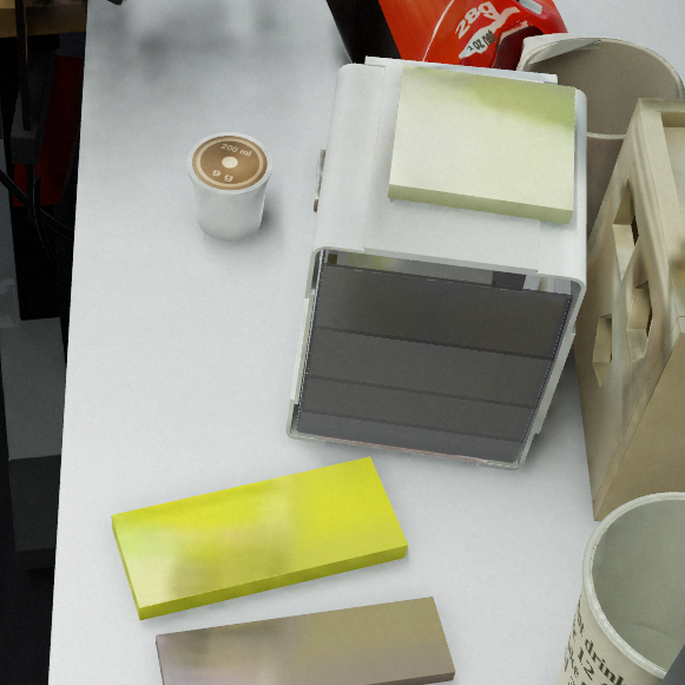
Along the viewing direction, how far away is the white plastic container? I need it in cm. Round it. Answer in a sentence. Answer: The distance from the camera to the white plastic container is 68 cm.
How wide is the small white cup seen at [242, 165] from the gripper's point of view? I need it in cm. Round it. Answer in a sentence. Answer: A grasp on the small white cup seen at [242, 165] requires a jaw opening of about 4 cm.
What's the physical length of the small white cup seen at [242, 165]? I need it in cm. Round it. Answer in a sentence. Answer: Measured along its longest side, the small white cup seen at [242, 165] is about 6 cm.
What is the depth value of the small white cup seen at [242, 165]? I need it in cm. Round it. Answer in a sentence. Answer: The small white cup seen at [242, 165] is at a depth of 80 cm.
